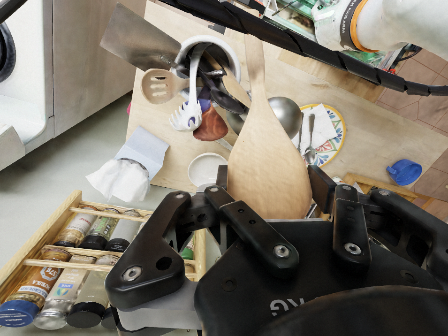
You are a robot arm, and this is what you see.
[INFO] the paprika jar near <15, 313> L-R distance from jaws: left: 34.9 cm
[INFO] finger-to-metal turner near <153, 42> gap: 33.5 cm
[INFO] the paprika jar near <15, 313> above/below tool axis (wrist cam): down: 24.9 cm
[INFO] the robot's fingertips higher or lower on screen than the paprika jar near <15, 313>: higher
